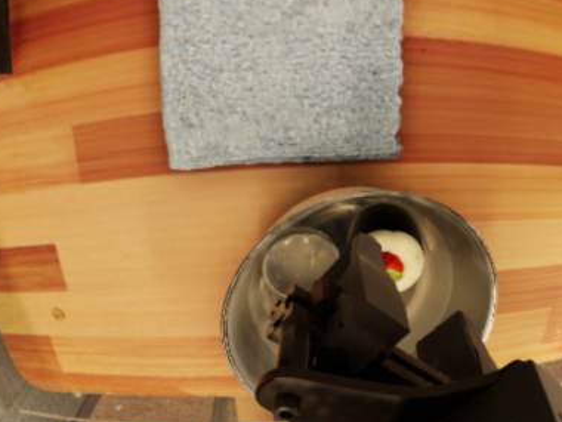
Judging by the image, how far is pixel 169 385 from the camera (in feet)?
0.709

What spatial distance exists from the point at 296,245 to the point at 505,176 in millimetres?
112

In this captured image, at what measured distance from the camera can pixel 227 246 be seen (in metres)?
0.189

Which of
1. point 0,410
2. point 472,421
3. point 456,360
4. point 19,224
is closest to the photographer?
point 472,421

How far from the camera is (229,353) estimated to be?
156 millimetres

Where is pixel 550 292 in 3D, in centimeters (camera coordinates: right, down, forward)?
(16.7, 4.6, 20.4)

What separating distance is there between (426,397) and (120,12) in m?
0.181

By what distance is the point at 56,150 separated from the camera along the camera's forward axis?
171 millimetres

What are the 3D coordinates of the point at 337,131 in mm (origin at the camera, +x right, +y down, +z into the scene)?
(24, -33, 163)

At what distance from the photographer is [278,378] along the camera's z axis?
0.067 m

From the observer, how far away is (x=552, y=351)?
220 mm

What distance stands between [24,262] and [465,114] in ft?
0.791

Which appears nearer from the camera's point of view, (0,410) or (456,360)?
(456,360)

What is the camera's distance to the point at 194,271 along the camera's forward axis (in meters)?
0.193

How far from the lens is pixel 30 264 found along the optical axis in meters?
0.189

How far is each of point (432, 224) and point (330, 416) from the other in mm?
121

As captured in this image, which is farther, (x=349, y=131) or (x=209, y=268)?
(x=209, y=268)
